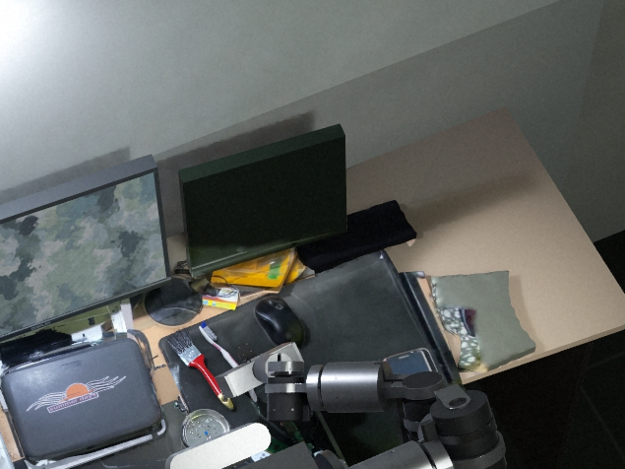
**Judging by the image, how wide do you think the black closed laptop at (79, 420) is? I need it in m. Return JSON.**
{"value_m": 0.27}

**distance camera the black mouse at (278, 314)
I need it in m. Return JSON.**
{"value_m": 4.49}

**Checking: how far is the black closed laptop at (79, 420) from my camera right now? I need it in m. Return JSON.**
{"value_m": 4.38}

